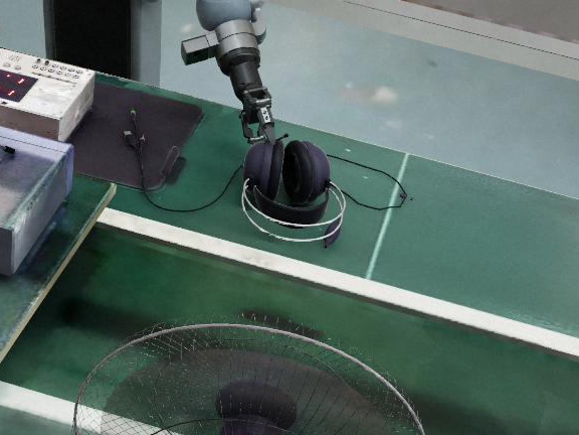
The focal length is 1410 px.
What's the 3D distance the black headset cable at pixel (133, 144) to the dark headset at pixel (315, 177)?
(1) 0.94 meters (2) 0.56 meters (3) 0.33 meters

3

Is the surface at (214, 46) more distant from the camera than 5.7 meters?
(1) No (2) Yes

1

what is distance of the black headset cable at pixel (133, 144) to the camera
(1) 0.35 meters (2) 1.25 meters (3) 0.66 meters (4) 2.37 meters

4

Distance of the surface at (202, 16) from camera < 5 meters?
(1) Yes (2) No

1

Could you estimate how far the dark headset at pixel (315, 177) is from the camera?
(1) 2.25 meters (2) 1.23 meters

1

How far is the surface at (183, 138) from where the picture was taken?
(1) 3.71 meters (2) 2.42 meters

2

